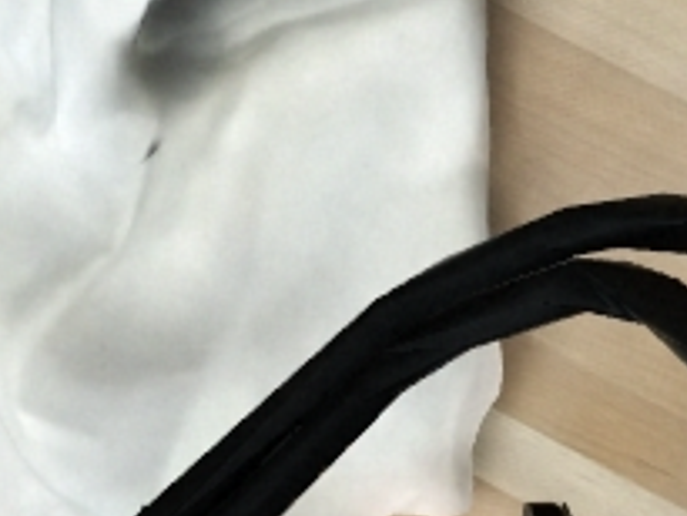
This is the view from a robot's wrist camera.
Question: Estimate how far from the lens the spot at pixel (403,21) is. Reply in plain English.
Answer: 166mm from the camera.

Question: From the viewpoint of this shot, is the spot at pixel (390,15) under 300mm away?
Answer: Yes.

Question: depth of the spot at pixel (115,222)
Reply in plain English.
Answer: Somewhere near 194mm.

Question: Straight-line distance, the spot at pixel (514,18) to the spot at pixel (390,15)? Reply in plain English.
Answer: My estimate is 36mm.

